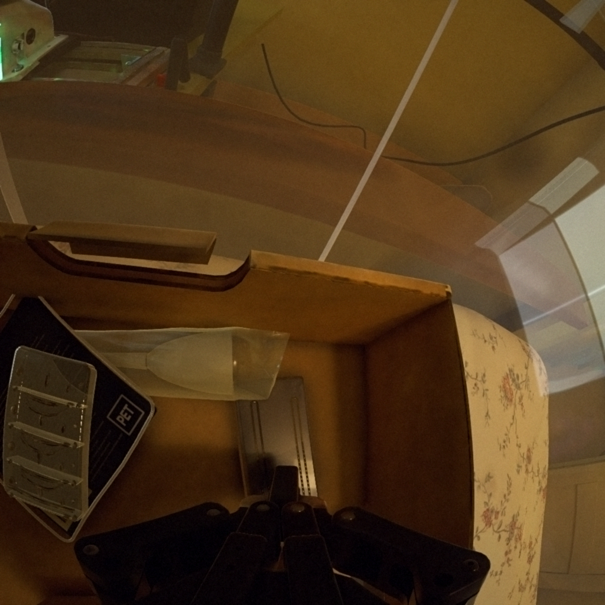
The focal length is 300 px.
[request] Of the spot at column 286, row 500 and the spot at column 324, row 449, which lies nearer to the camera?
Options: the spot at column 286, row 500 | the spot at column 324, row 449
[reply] the spot at column 286, row 500
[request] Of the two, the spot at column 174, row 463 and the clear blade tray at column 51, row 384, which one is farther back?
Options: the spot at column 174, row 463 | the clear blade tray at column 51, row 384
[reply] the spot at column 174, row 463
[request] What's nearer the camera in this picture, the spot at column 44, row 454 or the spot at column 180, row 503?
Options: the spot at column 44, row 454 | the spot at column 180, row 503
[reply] the spot at column 44, row 454
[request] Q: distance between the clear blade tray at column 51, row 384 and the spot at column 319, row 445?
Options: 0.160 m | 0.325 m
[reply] 0.160 m
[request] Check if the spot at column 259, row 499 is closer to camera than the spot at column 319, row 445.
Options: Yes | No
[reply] Yes
